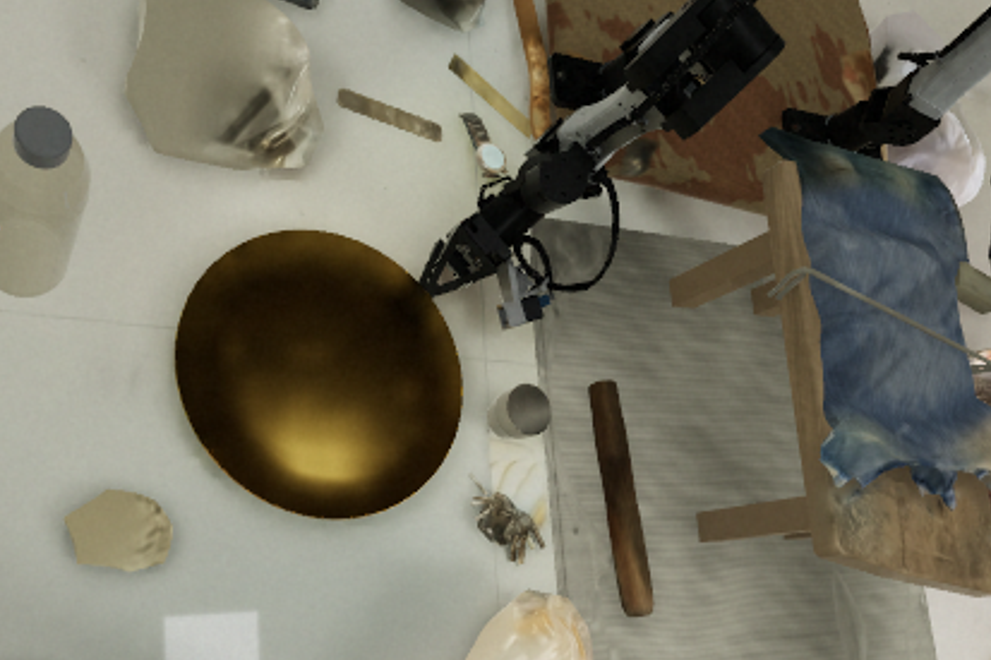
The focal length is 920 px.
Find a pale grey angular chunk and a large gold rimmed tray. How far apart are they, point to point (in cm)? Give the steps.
Pale grey angular chunk: at (205, 106), depth ≈ 100.4 cm
Large gold rimmed tray: at (332, 315), depth ≈ 102.2 cm
Offset across the image ≈ 26.4 cm
Depth offset = 102.2 − 100.4 = 1.8 cm
Straight-line distance = √(offset across the image² + depth offset²) = √(26.4² + 1.8²) = 26.5 cm
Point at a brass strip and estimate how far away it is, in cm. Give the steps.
Position in the image: (507, 114)
Edge pixels: (451, 59), (532, 133)
Apparent size = √((532 − 451)² + (133 − 59)²) = 110 px
Physical size ≈ 14.6 cm
Depth = focal length × physical size / apparent size = 920 × 14.6 / 110 = 122.1 cm
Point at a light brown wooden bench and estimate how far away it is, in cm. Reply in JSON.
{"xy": [874, 543], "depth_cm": 98.5}
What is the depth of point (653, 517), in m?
1.208
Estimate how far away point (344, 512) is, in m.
1.002
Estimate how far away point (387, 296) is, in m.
1.060
